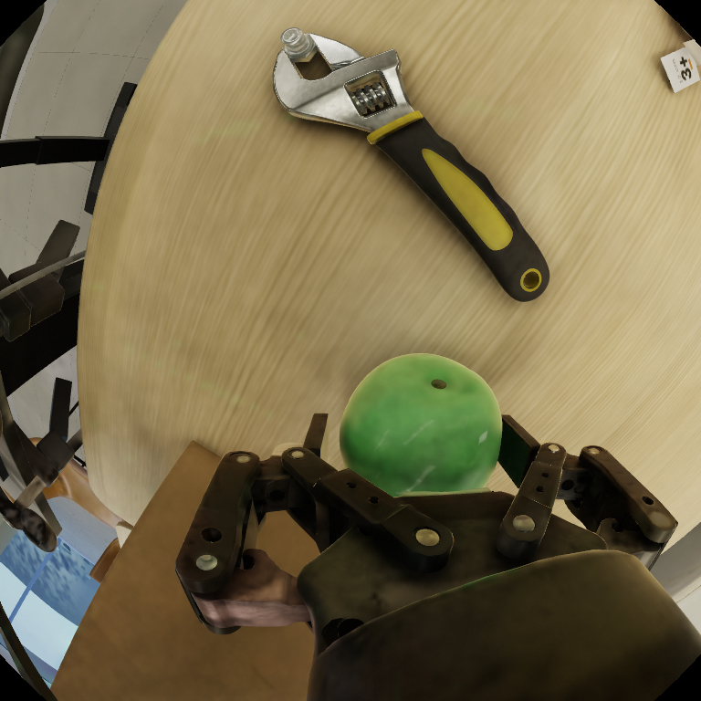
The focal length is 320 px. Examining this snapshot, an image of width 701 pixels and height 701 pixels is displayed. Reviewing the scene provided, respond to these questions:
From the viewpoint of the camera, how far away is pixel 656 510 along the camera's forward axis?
0.06m

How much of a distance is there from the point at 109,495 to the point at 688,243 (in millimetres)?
631

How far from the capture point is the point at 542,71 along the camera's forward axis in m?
0.09

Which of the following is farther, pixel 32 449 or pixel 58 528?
pixel 58 528

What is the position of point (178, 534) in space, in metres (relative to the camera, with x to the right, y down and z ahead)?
(-0.110, 0.117, 0.160)

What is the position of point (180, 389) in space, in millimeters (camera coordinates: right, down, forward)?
(-120, 27, 203)

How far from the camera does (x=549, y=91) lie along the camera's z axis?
98 millimetres

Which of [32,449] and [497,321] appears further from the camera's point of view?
[32,449]

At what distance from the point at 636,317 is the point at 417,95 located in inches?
7.09

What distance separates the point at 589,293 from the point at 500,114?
0.349ft

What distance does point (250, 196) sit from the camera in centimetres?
14.1

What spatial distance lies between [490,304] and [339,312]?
0.08m

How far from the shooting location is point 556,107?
4.00 inches

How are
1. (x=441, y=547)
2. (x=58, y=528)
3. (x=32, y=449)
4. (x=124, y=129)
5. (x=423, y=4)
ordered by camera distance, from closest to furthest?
(x=441, y=547) → (x=423, y=4) → (x=124, y=129) → (x=32, y=449) → (x=58, y=528)

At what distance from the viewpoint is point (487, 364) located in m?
0.17

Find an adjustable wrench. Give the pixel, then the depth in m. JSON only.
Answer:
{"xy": [508, 256], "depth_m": 0.126}

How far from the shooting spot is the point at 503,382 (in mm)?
174

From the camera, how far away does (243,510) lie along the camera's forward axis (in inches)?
3.19
